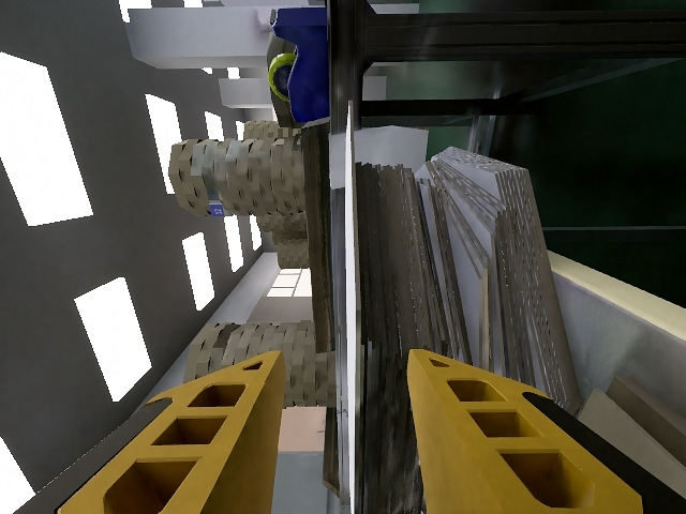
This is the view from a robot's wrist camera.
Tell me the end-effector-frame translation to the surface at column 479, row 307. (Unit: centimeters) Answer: right: 8.1 centimeters, down: 2.4 centimeters, forward: 6.0 centimeters
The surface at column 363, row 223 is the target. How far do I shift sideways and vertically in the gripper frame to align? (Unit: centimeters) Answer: right: 1.4 centimeters, up: 1.2 centimeters
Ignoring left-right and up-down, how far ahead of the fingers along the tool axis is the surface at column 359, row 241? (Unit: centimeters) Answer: 10.1 centimeters
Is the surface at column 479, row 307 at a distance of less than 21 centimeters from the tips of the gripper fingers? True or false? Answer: true
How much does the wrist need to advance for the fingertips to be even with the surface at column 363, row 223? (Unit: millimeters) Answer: 114 millimeters
